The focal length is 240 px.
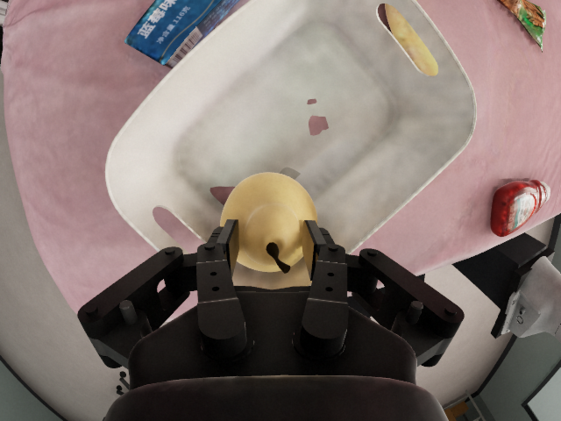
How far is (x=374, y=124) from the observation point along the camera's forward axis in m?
0.233

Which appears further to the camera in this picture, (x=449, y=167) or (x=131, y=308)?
(x=449, y=167)

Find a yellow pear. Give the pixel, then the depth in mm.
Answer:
(270, 226), 126 mm

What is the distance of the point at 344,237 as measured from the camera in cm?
17.3

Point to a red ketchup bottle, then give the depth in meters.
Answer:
[520, 208], 0.238 meters

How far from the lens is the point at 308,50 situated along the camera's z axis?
0.205 m

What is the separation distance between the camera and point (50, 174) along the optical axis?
0.225 meters

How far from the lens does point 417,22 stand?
4.46 inches

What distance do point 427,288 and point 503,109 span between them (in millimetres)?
355

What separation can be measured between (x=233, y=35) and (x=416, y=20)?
0.410 feet

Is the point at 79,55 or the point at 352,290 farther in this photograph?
the point at 79,55

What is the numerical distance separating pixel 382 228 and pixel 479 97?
229 mm

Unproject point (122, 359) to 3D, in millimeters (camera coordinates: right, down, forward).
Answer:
(-50, 47, 55)

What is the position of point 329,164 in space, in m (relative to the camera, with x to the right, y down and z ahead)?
(0.050, -0.047, 0.244)

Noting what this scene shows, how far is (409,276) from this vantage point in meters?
0.089

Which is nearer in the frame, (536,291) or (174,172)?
(174,172)

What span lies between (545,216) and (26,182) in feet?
3.093

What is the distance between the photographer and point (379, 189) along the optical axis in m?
0.180

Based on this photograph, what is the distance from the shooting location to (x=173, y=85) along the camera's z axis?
5.04 inches
